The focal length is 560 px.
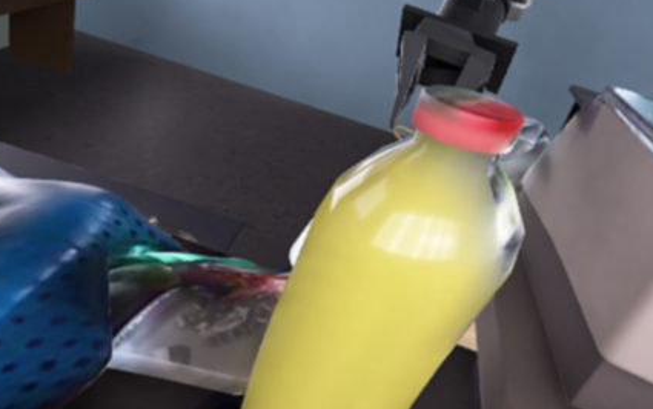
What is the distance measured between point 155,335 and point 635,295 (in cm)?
30.3

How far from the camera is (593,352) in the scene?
35.6 cm

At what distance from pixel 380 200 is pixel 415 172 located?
0.017 meters

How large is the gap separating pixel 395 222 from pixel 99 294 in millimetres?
256

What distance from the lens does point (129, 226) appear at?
17.45 inches

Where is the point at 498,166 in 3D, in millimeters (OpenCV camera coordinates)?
(71, -16, 230)

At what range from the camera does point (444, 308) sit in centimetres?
23.2

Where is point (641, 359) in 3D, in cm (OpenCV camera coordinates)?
(18.1, 8.8, 32.9)

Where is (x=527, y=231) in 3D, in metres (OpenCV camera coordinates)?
(0.191, 0.024, 0.536)

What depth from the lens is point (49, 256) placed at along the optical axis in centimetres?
37.2

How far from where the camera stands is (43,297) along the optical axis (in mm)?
355

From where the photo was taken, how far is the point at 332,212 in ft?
0.759

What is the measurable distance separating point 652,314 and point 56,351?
0.346 meters

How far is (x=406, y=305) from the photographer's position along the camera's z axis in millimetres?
228

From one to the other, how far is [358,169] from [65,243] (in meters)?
0.248

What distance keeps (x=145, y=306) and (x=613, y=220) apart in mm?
326

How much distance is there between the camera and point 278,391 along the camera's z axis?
291 mm

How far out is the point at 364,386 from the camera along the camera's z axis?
26.7 centimetres
